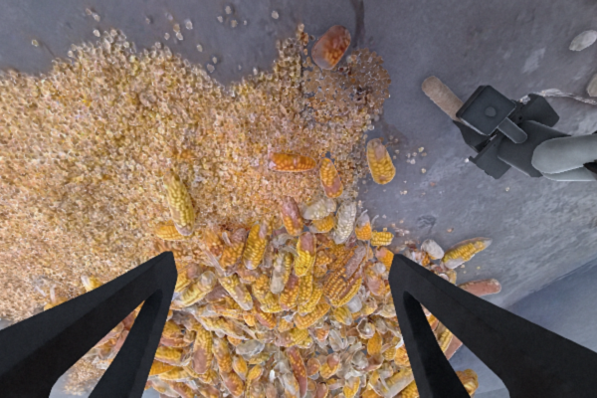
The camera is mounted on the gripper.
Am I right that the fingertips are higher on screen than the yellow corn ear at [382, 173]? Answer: No.
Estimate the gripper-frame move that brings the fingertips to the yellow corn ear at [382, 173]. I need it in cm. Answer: 15.7 cm right, then 10.8 cm down, then 33.1 cm forward.
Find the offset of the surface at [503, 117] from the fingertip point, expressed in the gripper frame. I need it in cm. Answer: 24.5 cm right, then 0.6 cm up, then 23.0 cm forward.
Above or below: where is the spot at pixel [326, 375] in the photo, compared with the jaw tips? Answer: Below.
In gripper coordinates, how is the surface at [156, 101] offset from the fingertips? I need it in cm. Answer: 18.4 cm left, then 0.5 cm up, then 33.1 cm forward.
